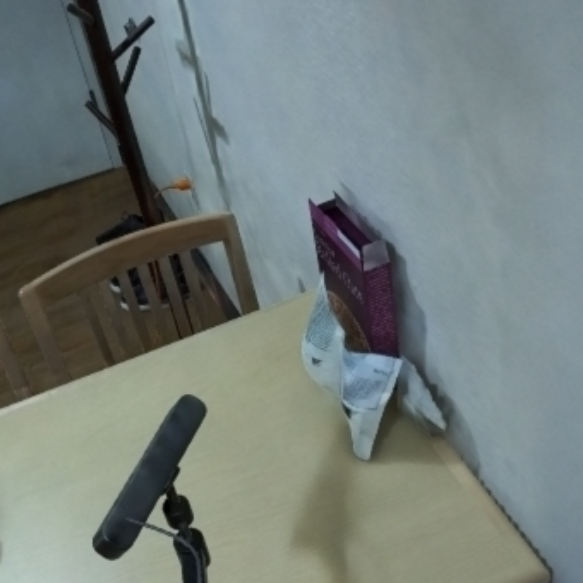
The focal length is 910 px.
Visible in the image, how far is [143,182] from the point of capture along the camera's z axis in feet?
7.33

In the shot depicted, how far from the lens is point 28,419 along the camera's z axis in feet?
5.42

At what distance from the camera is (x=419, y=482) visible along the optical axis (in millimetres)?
1422

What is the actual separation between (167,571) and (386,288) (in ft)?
1.81

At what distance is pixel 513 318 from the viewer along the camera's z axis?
1.15 m

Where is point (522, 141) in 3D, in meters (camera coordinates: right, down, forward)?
(0.243, -0.158, 0.983)

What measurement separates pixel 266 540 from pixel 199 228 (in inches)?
29.37

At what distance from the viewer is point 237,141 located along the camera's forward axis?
2.06 m

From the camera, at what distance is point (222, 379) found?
1663mm

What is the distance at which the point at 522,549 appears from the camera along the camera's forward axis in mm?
1305

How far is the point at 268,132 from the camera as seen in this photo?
181.7cm

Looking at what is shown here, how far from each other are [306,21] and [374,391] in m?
0.58

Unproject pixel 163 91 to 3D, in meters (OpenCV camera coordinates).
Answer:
(-0.365, -0.566, 2.605)
